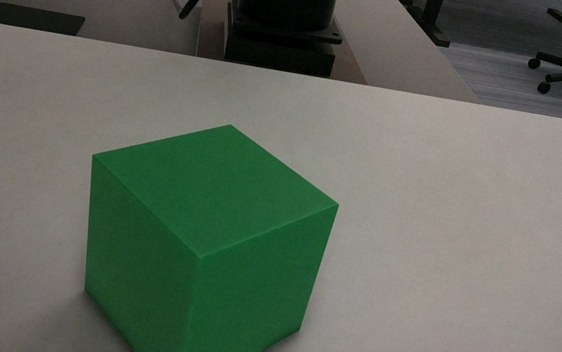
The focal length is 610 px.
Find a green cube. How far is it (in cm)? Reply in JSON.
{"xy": [246, 225], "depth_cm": 15.4}
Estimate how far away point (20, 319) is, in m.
0.177
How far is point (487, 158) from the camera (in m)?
0.338
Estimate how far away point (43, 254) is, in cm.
20.1
